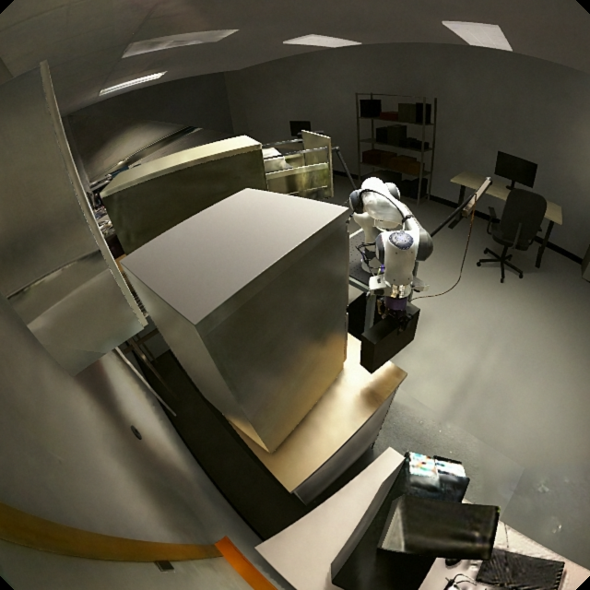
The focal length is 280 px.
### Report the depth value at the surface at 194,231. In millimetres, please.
665 millimetres

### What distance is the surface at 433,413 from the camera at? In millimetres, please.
1708 millimetres

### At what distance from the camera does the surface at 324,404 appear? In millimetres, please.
995 millimetres

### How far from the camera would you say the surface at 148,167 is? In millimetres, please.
1082 millimetres

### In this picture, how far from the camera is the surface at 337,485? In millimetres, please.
1445 millimetres

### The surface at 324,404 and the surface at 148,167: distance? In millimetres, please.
1271 millimetres

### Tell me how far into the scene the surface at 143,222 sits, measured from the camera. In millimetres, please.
1064 millimetres

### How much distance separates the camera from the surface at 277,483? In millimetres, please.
1492 millimetres

